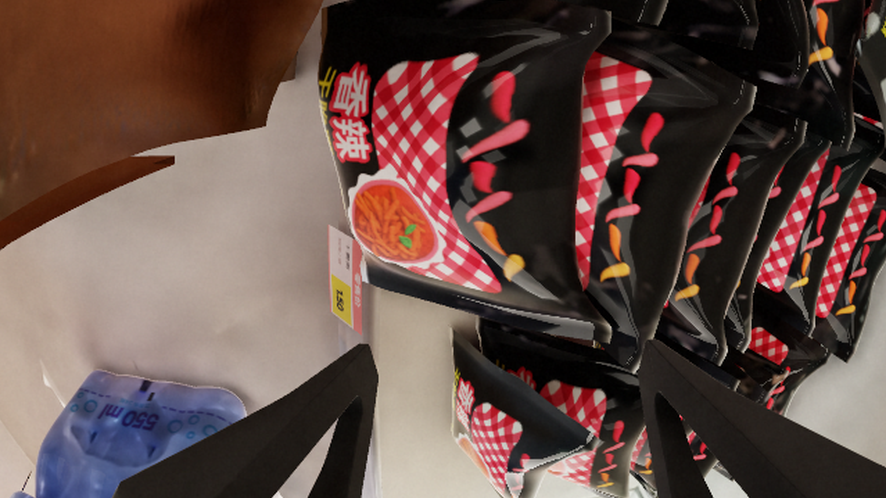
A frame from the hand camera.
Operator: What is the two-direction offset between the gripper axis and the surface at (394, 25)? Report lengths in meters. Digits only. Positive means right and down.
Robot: -0.049, -0.089
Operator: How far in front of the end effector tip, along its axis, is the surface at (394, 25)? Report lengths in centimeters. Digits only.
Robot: 10.1
